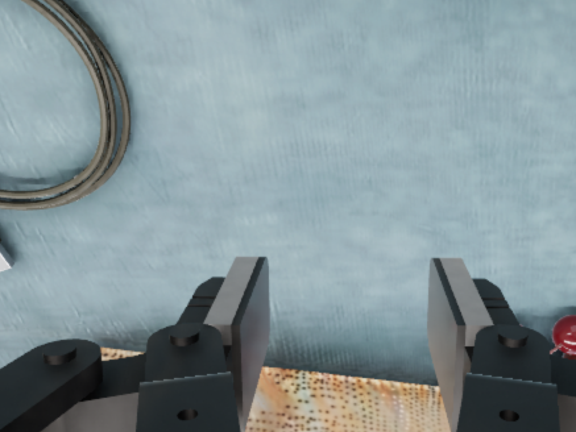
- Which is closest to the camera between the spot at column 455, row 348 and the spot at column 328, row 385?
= spot at column 455, row 348
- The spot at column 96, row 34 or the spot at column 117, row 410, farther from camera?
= spot at column 96, row 34
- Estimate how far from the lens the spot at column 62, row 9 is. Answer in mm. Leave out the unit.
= 268
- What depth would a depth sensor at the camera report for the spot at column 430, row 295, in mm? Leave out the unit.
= 157
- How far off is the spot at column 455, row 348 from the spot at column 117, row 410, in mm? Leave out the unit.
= 57
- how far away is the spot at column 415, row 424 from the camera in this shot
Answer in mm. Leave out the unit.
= 343
